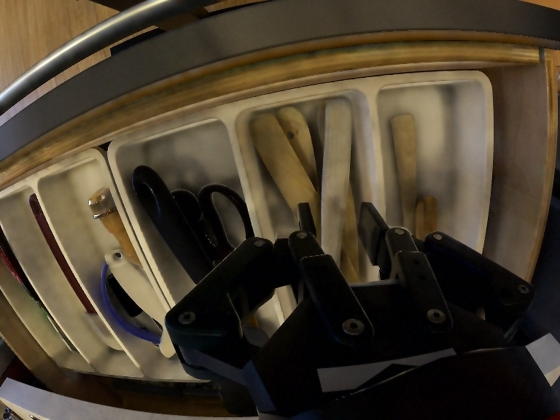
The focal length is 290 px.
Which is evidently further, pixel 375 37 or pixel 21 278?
pixel 21 278

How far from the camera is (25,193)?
0.24m

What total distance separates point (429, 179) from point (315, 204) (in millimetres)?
111

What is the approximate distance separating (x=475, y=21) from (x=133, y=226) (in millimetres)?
253

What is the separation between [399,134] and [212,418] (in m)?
0.28

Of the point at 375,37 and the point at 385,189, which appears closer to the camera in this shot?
the point at 375,37

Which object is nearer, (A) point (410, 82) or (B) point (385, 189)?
(A) point (410, 82)

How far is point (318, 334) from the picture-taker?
0.08 m

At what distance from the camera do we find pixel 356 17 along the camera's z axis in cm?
9.2

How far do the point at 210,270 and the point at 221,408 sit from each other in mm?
267

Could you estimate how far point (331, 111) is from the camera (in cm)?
18.4

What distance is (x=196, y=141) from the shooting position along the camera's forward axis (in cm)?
22.0

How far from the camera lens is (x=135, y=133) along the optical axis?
175mm

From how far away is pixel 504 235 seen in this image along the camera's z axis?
0.668 feet

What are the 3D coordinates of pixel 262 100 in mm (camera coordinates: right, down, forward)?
(-11, -68, 167)

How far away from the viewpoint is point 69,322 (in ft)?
0.92

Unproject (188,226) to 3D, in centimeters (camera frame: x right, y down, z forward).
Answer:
(-7.3, 1.3, 22.0)
